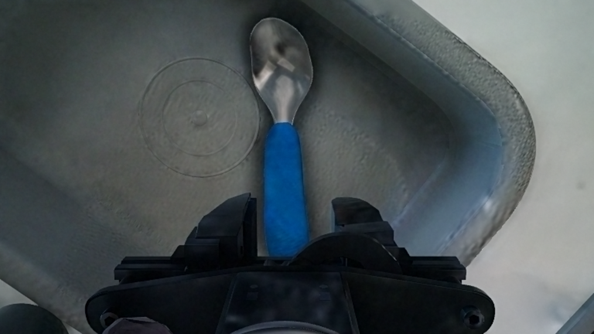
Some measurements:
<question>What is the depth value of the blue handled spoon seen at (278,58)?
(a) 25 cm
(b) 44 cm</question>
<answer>(a)</answer>
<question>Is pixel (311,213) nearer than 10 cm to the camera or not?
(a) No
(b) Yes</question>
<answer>(a)</answer>
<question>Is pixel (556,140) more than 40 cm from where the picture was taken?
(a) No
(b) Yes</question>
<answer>(a)</answer>
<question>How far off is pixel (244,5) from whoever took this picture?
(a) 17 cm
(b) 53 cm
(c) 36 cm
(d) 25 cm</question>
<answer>(d)</answer>
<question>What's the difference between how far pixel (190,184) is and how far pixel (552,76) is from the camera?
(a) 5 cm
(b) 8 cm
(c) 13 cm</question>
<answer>(b)</answer>
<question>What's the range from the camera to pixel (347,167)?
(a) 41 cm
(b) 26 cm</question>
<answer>(b)</answer>
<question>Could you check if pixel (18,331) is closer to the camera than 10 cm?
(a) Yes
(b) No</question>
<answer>(b)</answer>
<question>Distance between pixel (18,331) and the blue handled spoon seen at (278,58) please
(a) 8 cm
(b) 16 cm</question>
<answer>(b)</answer>
